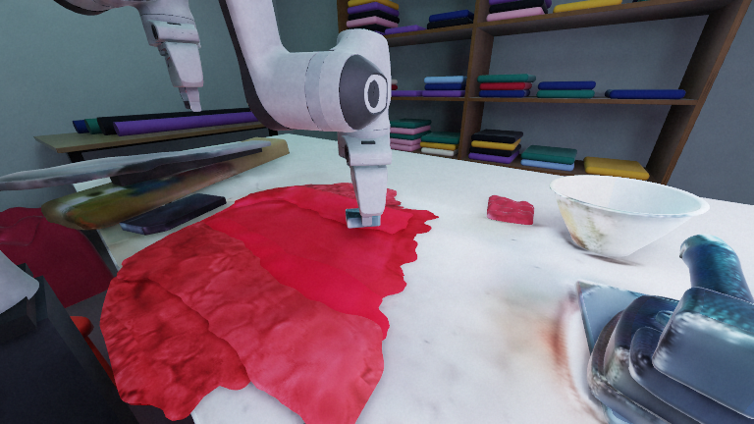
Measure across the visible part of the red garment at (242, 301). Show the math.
True size: about 38.5 cm
Endpoints: (105, 298), (380, 304)
Apparent size = sqrt((380 - 105)^2 + (304 - 298)^2) = 275 px
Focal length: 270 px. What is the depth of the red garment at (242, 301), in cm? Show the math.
Distance = focal length * true size / apparent size = 270 * 38.5 / 275 = 37.8 cm
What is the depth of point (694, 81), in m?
1.359
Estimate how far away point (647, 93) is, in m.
1.363
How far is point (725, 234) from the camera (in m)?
0.529
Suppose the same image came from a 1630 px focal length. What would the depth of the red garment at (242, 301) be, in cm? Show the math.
Distance = focal length * true size / apparent size = 1630 * 38.5 / 275 = 228.2 cm
